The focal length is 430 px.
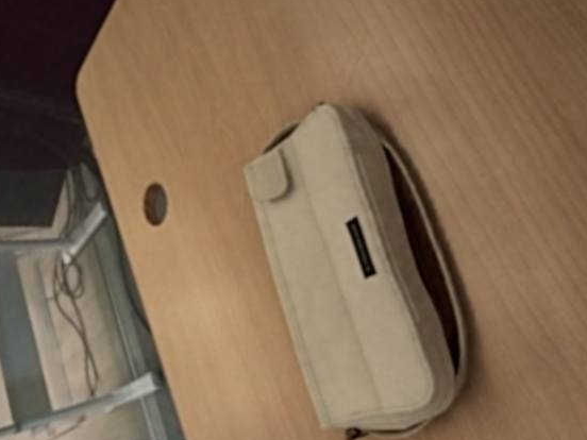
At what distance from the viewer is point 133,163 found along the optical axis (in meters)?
0.526

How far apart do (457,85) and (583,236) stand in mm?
115

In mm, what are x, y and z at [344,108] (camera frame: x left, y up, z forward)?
(-33, 72, 301)

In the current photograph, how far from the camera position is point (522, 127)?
25.8cm

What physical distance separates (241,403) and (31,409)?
1.587 m

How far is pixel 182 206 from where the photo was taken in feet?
1.520

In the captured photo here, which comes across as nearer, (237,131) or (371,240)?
(371,240)

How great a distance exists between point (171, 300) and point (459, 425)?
12.66 inches

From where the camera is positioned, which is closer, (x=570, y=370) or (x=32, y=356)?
(x=570, y=370)

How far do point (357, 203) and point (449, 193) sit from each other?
0.201 feet

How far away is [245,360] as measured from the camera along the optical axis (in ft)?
1.310

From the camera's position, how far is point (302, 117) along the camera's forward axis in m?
0.361

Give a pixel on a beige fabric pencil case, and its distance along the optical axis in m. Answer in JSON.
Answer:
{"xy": [344, 260], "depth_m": 0.282}

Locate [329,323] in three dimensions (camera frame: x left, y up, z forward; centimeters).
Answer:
(-2.4, -7.3, 29.5)

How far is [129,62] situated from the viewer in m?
0.531

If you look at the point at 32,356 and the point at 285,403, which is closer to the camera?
the point at 285,403

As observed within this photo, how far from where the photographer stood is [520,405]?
0.250 meters

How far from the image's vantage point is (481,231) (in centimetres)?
26.9
